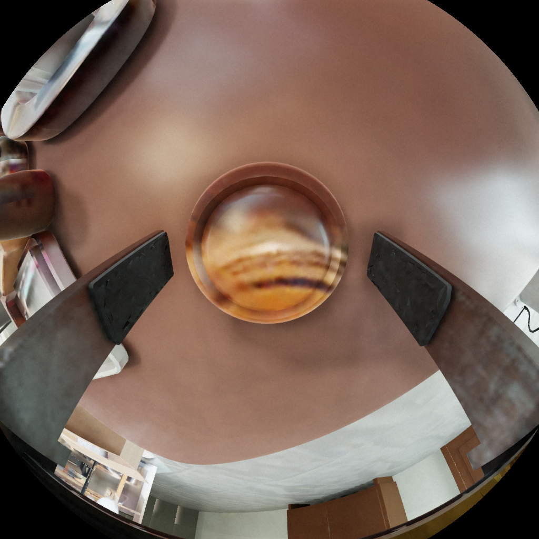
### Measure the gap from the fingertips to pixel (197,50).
Approximately 12.9 cm

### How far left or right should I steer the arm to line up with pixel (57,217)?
Left by 16.4 cm

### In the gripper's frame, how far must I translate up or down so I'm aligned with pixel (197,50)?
Up by 11.8 cm

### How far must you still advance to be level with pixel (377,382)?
Approximately 1.0 cm

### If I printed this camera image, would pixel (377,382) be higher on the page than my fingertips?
No

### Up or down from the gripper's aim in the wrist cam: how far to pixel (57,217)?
Up by 2.5 cm

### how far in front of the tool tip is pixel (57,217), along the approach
Approximately 2.2 cm

